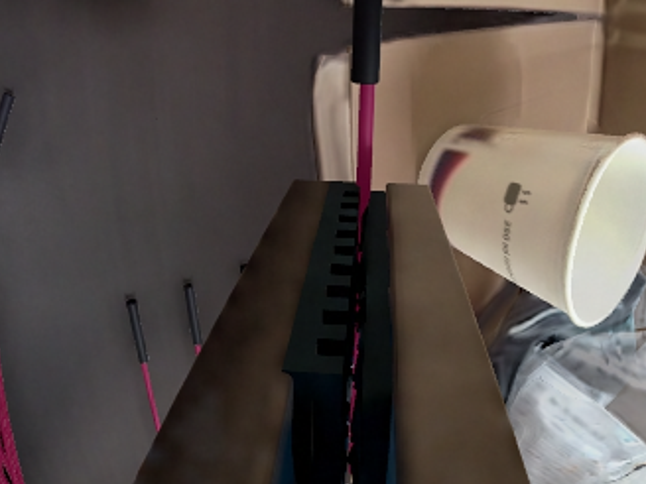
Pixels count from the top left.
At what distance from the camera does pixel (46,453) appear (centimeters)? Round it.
I'd say 17 centimeters.

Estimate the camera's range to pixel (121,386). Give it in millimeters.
That's 180 millimeters.

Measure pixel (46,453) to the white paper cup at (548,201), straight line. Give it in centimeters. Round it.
Just about 19 centimeters.

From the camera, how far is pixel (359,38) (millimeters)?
Roughly 62 millimeters.

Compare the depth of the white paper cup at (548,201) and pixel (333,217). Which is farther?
That would be the white paper cup at (548,201).

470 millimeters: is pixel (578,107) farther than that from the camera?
no

